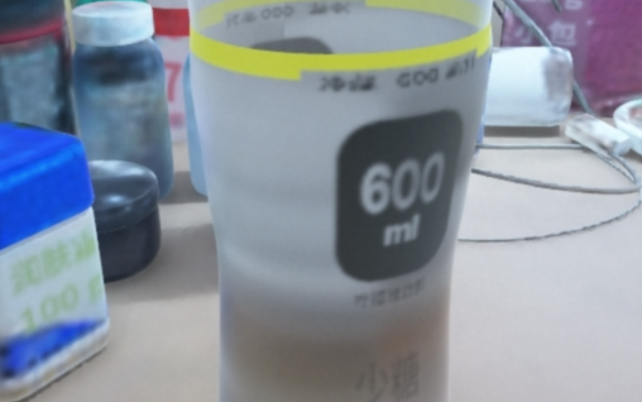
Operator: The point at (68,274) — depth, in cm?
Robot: 28.6 centimetres.
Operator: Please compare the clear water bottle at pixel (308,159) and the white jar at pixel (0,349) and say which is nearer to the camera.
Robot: The clear water bottle.
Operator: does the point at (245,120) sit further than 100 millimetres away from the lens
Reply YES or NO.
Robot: YES.
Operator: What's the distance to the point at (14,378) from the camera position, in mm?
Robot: 276 millimetres.
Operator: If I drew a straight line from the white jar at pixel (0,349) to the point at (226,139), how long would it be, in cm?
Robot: 14.9 centimetres.
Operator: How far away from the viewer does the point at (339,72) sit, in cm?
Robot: 15.8 centimetres.
